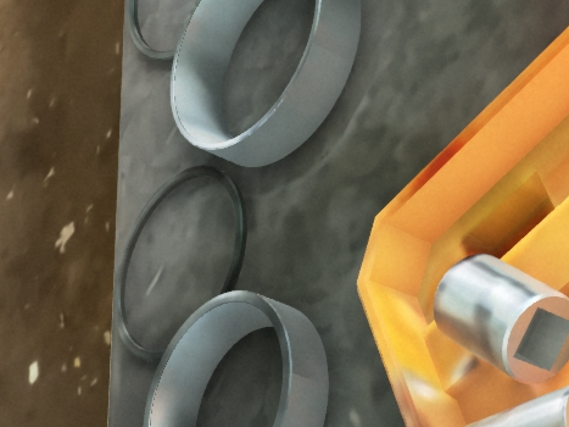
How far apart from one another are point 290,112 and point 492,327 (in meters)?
0.159

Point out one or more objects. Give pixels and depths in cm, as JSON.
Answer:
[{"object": "thin dark ring", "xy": [134, 347], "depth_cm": 63.0}, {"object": "socket", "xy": [503, 319], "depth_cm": 44.4}, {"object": "metal bearing ring", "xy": [294, 332], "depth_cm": 54.6}]

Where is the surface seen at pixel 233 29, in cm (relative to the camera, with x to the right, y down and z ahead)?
(-1.9, -6.8, 64.6)

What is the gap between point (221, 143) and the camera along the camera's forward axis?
598 millimetres

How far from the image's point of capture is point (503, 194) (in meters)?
0.496

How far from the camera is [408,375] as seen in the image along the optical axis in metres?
0.478

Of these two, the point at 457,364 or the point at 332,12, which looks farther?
the point at 332,12

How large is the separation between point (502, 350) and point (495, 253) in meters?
0.065

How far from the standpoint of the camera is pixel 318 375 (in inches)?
21.38

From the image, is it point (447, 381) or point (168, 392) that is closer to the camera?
point (447, 381)

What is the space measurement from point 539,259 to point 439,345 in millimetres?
40

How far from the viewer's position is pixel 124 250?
656mm

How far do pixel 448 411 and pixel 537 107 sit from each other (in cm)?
8.7

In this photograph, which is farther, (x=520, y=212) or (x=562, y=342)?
(x=520, y=212)

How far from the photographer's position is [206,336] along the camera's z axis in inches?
23.09

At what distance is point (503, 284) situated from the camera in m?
0.453

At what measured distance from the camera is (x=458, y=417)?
478 millimetres

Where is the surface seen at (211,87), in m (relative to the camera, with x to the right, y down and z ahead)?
(-0.027, -0.046, 0.642)
